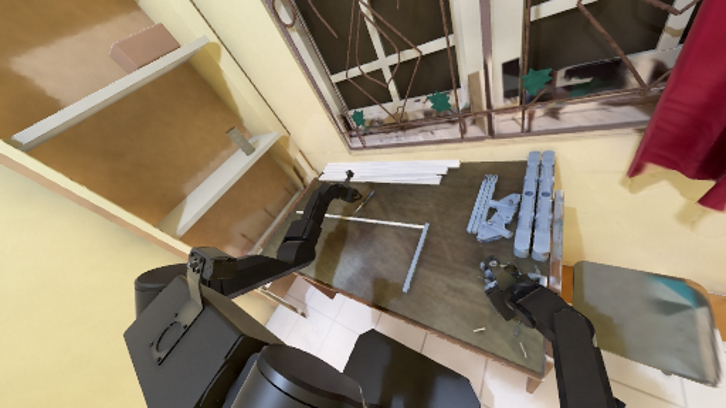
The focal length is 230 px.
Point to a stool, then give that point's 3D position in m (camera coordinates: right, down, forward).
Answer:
(641, 309), at (1.109, 0.420, 0.900)

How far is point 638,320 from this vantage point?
34.77 inches

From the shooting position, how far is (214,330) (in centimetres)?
29.4

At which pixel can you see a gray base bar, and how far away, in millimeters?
(542, 217), 677 millimeters

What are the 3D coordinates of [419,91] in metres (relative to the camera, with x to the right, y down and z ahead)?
(0.236, -0.474, 0.951)

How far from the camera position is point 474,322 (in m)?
0.616

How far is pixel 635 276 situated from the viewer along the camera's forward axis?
969mm

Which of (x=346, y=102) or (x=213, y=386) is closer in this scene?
(x=213, y=386)

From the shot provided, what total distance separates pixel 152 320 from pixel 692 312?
1.652 meters

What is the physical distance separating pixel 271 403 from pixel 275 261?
0.499m

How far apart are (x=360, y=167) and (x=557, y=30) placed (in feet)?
3.023

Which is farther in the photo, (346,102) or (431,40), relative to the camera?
(346,102)

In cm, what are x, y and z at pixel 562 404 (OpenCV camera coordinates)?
(27.2, 27.4, 30.8)

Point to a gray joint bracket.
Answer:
(506, 203)

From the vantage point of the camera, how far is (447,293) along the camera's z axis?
0.692 metres

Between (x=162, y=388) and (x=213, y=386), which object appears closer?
(x=213, y=386)

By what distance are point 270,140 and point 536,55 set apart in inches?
51.15

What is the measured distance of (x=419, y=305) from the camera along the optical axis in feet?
2.312

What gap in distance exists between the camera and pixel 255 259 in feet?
2.058

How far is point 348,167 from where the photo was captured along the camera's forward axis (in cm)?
137.1

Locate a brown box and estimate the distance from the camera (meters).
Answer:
[138,53], 0.920 meters
